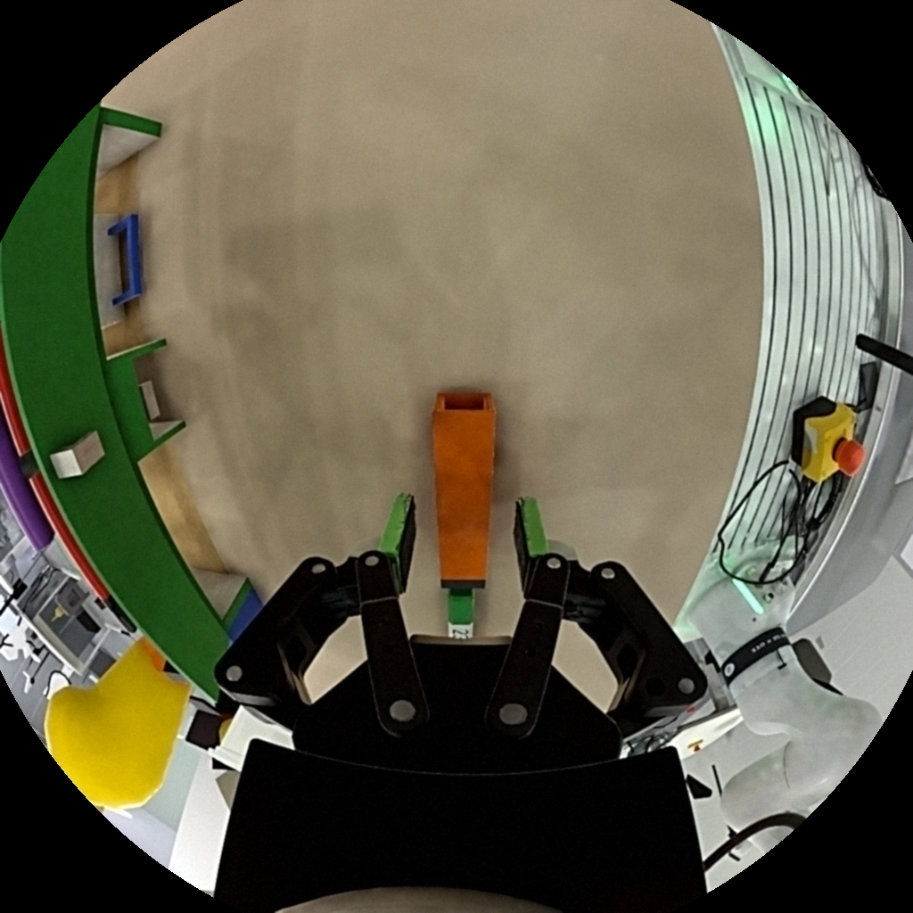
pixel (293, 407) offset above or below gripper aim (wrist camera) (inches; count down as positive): -1.8
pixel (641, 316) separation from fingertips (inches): 4.8
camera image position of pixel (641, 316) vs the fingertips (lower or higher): higher
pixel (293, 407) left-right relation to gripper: left
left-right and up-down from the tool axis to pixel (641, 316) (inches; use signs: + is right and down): [3.1, -3.6]
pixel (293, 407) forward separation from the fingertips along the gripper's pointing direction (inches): 0.7
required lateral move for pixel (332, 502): left
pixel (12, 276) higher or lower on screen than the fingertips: higher
